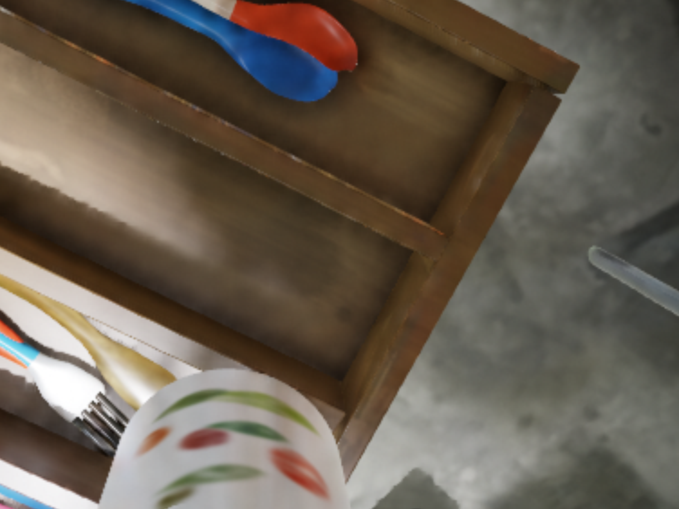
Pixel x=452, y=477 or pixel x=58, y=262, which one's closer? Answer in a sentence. Of pixel x=452, y=477 and pixel x=58, y=262, the one nearer the lens is pixel x=58, y=262.
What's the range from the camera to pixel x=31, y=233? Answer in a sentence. Relative to the camera, pixel x=31, y=233 sits at a depth of 39.6 centimetres.
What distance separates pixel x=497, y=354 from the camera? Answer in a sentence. Judging by eye, pixel x=497, y=354 is 117.8 centimetres from the camera.
